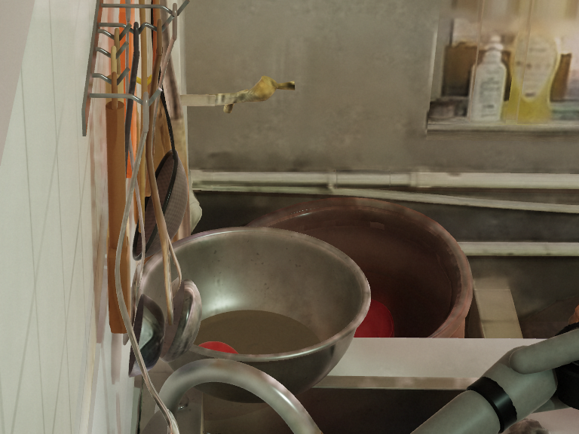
From the camera's viewpoint, the closer of the spot at pixel [272, 258] and the spot at pixel [442, 304] is the spot at pixel [272, 258].
The distance from the camera to the silver tap at [232, 374] comes out to 155 cm.
The straight-line distance between the hanging wooden spatula at [160, 222] and the spot at pixel [442, 304] is 156 cm.
Of the long thin brown stick at [144, 43] and the spot at pixel [298, 395], the one with the larger depth is the spot at pixel [298, 395].
Between the spot at pixel [265, 427] and the hanging wooden spatula at [160, 222], the lens is nearest to the hanging wooden spatula at [160, 222].
The long thin brown stick at [144, 43] and the silver tap at [232, 374] sit about 34 cm from each other.
The camera is separated from the spot at pixel [313, 321] by 210 cm.
